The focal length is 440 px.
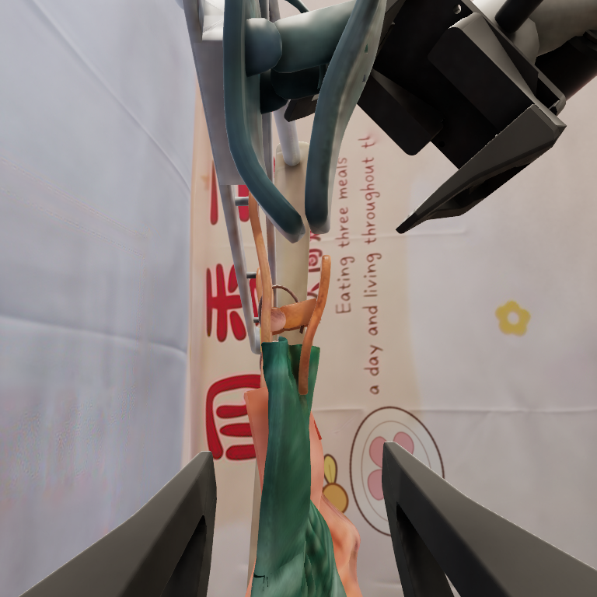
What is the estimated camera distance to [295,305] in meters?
0.152

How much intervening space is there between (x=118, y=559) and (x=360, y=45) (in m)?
0.079

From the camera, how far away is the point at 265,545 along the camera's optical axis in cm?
10.9

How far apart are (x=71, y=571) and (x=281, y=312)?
0.322ft

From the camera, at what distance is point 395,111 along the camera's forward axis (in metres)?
0.246

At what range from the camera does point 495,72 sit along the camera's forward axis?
7.94 inches

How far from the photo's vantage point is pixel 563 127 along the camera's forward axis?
0.665 feet

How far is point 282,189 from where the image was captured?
0.331 m

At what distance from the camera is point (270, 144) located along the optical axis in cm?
12.3

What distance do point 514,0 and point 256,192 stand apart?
0.225 meters

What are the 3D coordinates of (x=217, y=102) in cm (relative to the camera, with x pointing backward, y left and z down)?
(-10.9, 2.0, -4.8)

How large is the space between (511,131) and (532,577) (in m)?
0.188

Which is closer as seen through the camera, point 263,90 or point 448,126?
point 263,90

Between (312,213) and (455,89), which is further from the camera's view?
(455,89)

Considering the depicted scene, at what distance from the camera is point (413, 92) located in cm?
25.5

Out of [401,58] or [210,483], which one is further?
[401,58]

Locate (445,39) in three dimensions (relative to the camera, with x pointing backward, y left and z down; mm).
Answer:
(-206, -68, -120)
